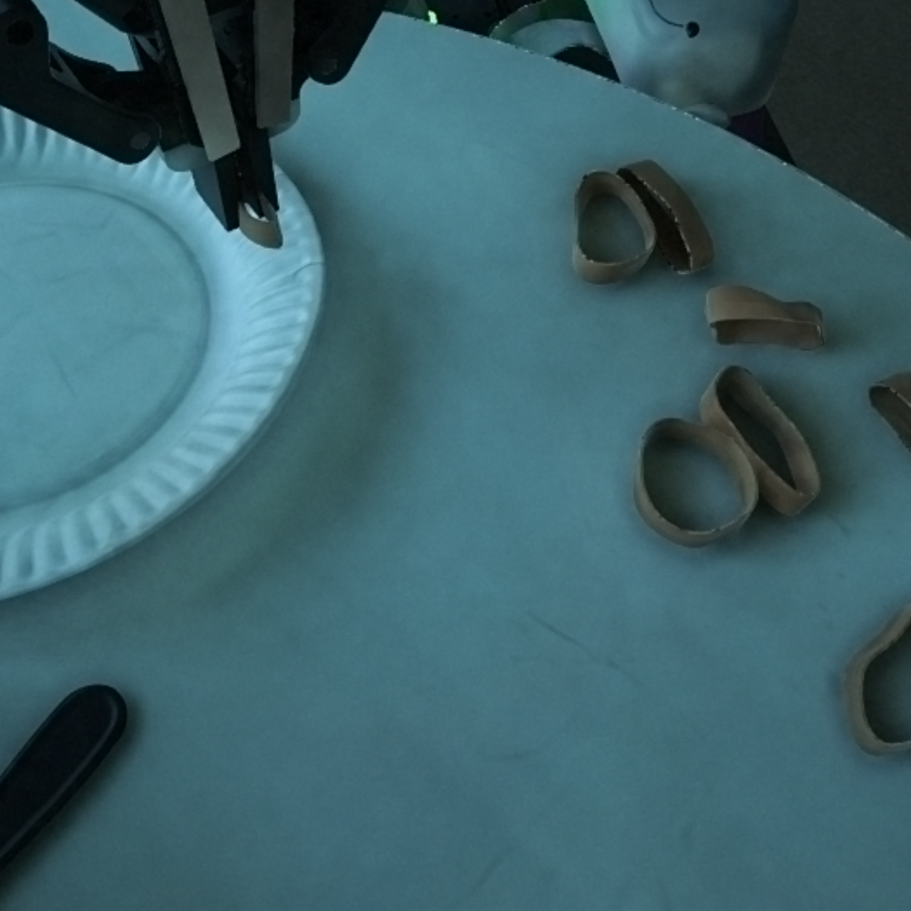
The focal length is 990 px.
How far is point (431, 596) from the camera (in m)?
0.303
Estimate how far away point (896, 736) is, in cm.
29.0
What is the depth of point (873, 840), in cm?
27.4
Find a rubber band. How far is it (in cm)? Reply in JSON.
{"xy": [755, 403], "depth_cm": 34.4}
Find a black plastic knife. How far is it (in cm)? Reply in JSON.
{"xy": [92, 710], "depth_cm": 27.5}
